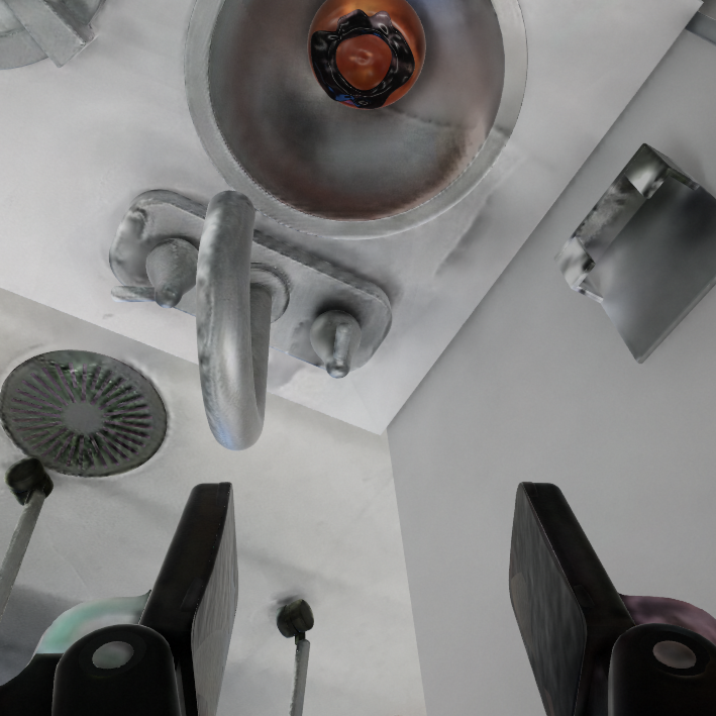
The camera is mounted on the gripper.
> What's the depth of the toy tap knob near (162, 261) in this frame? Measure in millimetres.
approximately 384 millimetres
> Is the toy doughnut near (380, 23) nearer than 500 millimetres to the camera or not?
yes
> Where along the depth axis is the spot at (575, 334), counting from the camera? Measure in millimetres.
approximately 363 millimetres
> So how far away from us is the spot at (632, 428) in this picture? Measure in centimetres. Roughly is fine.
approximately 30 centimetres
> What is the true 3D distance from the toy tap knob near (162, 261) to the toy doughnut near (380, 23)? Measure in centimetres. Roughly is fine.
approximately 16 centimetres
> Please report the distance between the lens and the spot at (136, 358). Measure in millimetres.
approximately 994 millimetres
